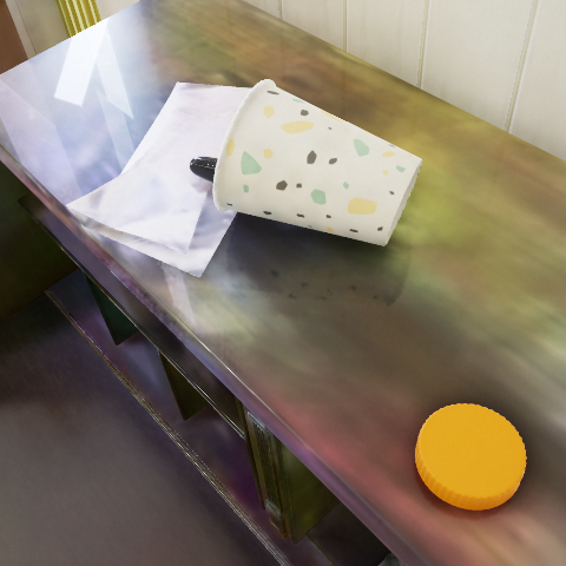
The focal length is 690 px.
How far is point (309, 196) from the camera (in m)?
0.41
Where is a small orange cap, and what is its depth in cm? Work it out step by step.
Pixel: (493, 462)
Opposite edges: (458, 506), (483, 406)
Apparent size = √((483 − 458)² + (506 − 406)²) = 103 px
True size ≈ 5.1 cm
Distance = focal length × true size / apparent size = 690 × 5.1 / 103 = 34.2 cm
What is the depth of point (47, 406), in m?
0.70
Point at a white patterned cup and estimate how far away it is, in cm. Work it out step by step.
Pixel: (346, 198)
Opposite edges: (225, 135), (397, 221)
Apparent size = √((397 − 225)² + (221 − 135)²) = 192 px
True size ≈ 11.3 cm
Distance = focal length × true size / apparent size = 690 × 11.3 / 192 = 40.6 cm
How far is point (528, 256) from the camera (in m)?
0.42
